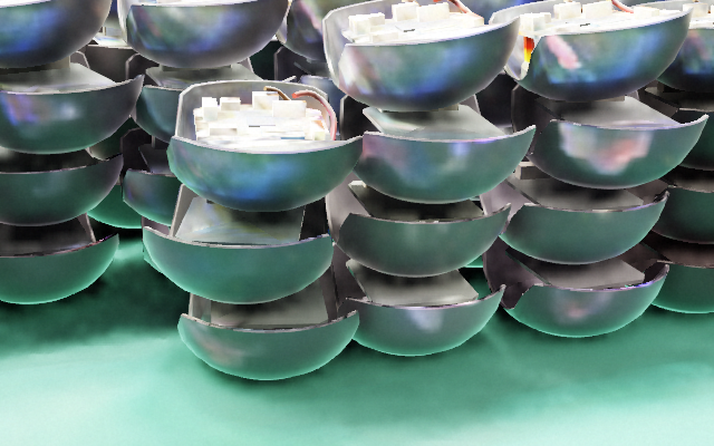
Operator: Could you estimate how far the point at (504, 202) is from the camera? Roughly is fine.
Robot: 51 centimeters
Operator: Which of these two is further from the camera: the point at (96, 154), the point at (89, 128)?
Robot: the point at (96, 154)
Operator: Which is nearer to the camera, would you say: the point at (319, 75) or the point at (552, 87)?
Robot: the point at (552, 87)
Operator: From this vantage point, how far off is the point at (239, 444)? Roughly is fine.
Robot: 40 centimeters
Operator: What distance is the point at (647, 123) from the camera at? Roughly is fine.
Robot: 45 centimeters
